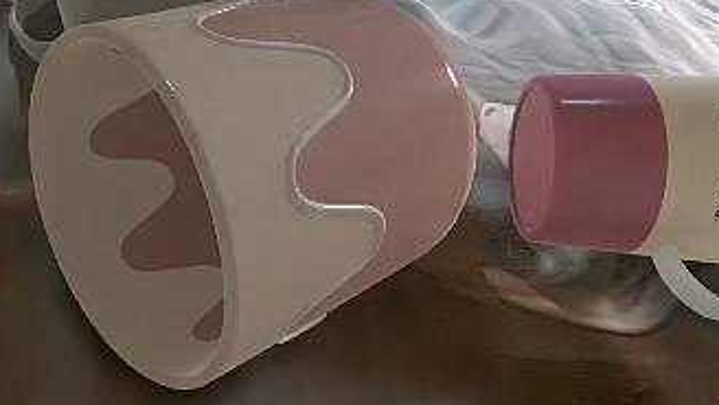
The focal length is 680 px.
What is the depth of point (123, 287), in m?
0.170
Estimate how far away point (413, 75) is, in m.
0.157
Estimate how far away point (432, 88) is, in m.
0.161
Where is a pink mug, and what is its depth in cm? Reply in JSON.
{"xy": [176, 149], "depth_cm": 19.3}
